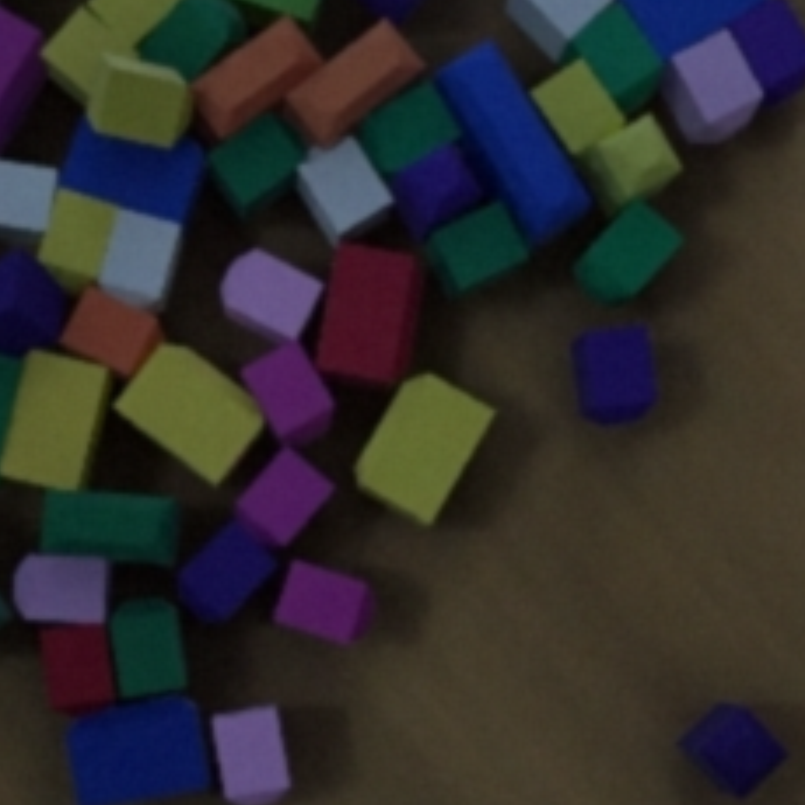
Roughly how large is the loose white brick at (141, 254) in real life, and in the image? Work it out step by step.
Physical span ~ 1.1 cm
Edge pixels: (128, 303), (153, 217)
Span in pixels = sqrt((153 - 128)**2 + (303 - 217)**2) = 90 px
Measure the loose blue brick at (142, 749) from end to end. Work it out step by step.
Physical span ~ 1.6 cm
Edge pixels: (70, 763), (202, 739)
Span in pixels = sqrt((202 - 70)**2 + (763 - 739)**2) = 134 px
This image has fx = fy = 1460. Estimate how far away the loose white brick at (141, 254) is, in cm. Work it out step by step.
Depth = focal length * physical span / span in pixels = 1460 * 1.1 / 90 = 17.8 cm
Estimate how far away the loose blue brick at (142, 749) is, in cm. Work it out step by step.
Depth = focal length * physical span / span in pixels = 1460 * 1.6 / 134 = 17.4 cm
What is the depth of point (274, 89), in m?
0.181
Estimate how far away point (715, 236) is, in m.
0.191
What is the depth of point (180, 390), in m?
0.181
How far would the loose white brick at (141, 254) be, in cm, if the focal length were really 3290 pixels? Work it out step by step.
Depth = focal length * physical span / span in pixels = 3290 * 1.1 / 90 = 40.2 cm
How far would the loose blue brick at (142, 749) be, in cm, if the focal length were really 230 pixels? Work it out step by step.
Depth = focal length * physical span / span in pixels = 230 * 1.6 / 134 = 2.7 cm
